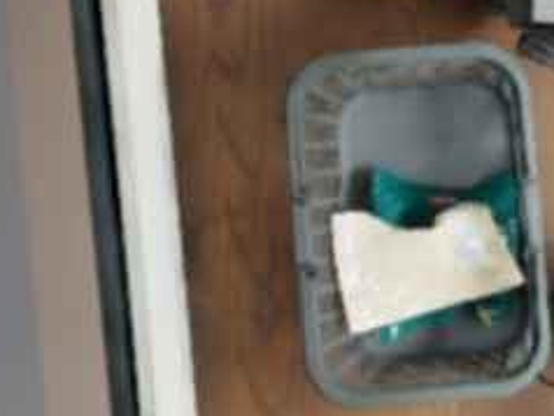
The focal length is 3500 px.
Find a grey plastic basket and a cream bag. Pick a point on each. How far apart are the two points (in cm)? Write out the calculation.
Grey plastic basket: pixel (464, 147), depth ≈ 452.5 cm
Cream bag: pixel (466, 270), depth ≈ 440.8 cm
Offset across the image ≈ 15.2 cm
Depth offset = 452.5 - 440.8 = 11.7 cm
Total distance = √(offset across the image² + depth offset²) = √(15.2² + 11.7²) = 19.2 cm
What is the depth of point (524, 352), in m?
4.361
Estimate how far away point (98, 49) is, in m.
4.400
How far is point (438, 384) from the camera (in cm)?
429.1
